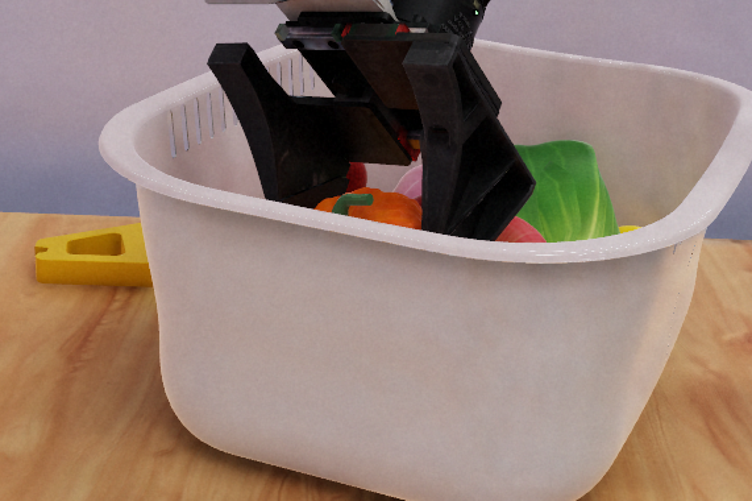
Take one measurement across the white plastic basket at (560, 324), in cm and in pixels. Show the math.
Real span ≈ 26.9 cm
Opposite edges: (141, 225), (688, 306)
Apparent span = √((688 − 141)² + (306 − 225)²) = 553 px
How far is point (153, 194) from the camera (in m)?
0.55
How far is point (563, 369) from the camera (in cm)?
52.6
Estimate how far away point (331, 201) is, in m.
0.59
